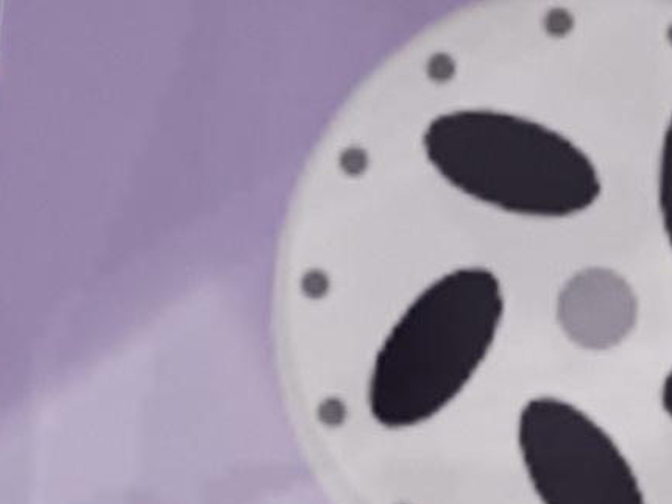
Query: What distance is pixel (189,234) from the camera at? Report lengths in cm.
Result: 11.1 cm
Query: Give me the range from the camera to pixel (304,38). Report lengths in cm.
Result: 11.2 cm
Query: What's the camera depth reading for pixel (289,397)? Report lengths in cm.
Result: 11.0 cm
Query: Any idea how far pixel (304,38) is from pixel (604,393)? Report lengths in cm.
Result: 3.4 cm
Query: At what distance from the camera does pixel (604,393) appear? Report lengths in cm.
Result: 10.9 cm
